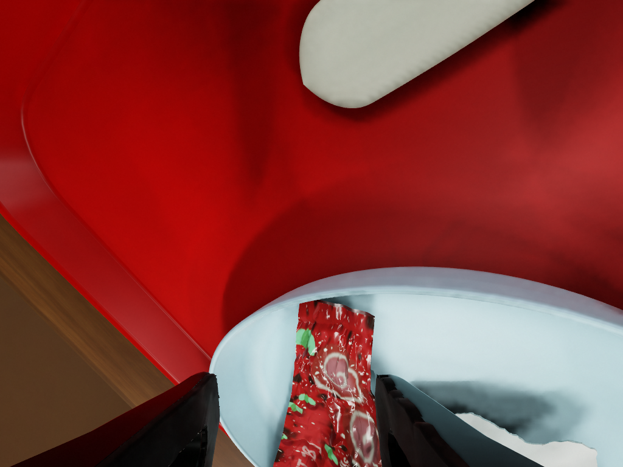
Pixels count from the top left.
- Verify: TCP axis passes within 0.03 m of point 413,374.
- No.
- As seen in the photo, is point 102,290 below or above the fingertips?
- Above.
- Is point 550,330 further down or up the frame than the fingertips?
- Up.
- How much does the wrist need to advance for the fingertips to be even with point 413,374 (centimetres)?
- Roughly 3.5 cm.
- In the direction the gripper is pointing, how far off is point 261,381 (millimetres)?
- Roughly 68 mm.
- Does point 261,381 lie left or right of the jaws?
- Left.
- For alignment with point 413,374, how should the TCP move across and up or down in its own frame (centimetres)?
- Right 4.0 cm, down 1.8 cm.
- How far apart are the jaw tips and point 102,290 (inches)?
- Roughly 4.3 in.
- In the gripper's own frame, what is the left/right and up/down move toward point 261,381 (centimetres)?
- Left 2.0 cm, down 4.5 cm.
